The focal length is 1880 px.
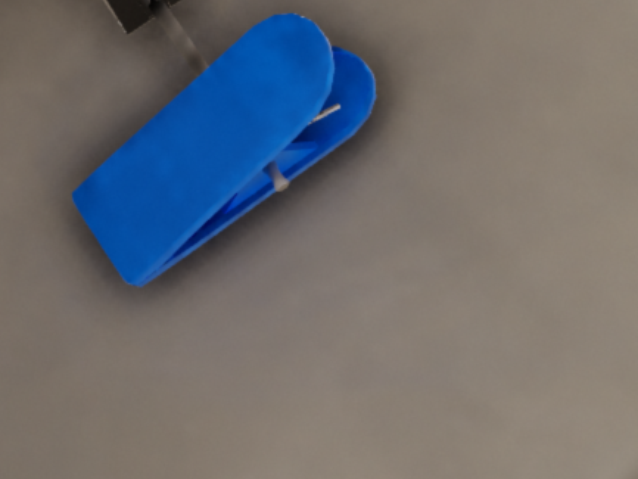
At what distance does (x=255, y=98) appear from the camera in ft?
1.057

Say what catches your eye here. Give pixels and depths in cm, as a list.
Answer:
- blue clip [149, 187]: 33.1 cm

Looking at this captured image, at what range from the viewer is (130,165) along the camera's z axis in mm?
333

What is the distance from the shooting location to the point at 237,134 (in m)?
0.323

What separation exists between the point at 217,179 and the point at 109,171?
0.022 meters

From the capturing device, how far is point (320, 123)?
13.37 inches

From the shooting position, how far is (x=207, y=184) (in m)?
0.326

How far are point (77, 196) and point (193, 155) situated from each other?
0.083 ft

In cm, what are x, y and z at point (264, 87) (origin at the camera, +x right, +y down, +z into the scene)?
(-0.9, -2.6, 32.1)

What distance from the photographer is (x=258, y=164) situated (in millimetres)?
322

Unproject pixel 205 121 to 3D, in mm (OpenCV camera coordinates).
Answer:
(-20, -20, 326)

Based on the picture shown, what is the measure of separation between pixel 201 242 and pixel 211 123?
0.024 m

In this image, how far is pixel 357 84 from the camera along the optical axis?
34.1 centimetres

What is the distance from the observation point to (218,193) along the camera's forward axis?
325 millimetres
